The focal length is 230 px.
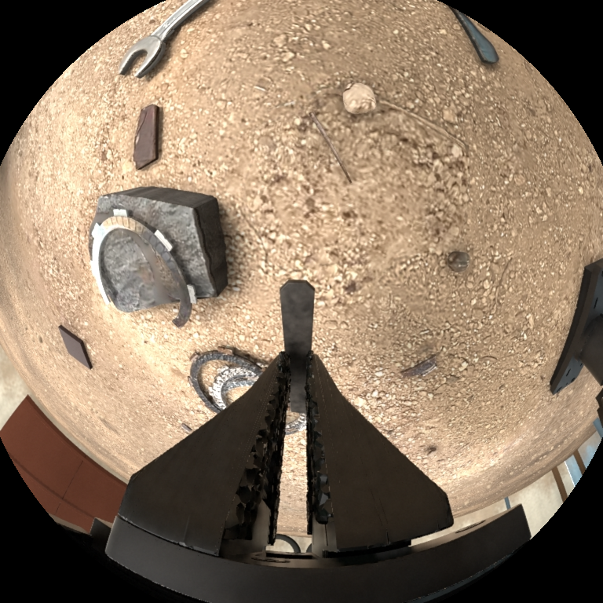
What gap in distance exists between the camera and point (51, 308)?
0.225 m

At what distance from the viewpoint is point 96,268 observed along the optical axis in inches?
5.58

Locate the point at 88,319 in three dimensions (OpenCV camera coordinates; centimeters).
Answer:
(-30.0, 2.5, 22.0)

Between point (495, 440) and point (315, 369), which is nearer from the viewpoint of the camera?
point (315, 369)

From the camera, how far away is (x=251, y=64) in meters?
0.090

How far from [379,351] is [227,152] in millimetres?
197

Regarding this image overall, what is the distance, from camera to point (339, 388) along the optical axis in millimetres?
215

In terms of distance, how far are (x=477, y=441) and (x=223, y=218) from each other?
0.430 m

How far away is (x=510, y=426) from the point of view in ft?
0.674

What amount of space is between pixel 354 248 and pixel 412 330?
87 millimetres

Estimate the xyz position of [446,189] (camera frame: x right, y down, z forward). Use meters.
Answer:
(0.098, -0.076, 0.120)

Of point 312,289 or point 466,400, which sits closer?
point 312,289

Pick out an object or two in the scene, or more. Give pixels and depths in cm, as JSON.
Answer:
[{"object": "broken clutch plate", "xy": [156, 241], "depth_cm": 12.3}, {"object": "grey flat stone block", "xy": [182, 214], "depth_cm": 11.6}, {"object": "brown broken fragment", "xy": [148, 126], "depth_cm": 10.8}, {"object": "small scrap", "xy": [428, 364], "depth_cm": 18.4}, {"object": "brown tile", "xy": [81, 352], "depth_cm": 24.9}, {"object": "mottled clutch plate", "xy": [219, 380], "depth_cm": 22.0}]

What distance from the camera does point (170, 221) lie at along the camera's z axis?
0.120 meters

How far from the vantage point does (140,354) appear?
23.6cm

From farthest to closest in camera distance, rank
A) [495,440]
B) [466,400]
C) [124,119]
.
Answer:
[495,440], [466,400], [124,119]

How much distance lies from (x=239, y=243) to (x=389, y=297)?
4.62 inches

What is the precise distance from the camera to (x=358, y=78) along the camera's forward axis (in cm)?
9.1
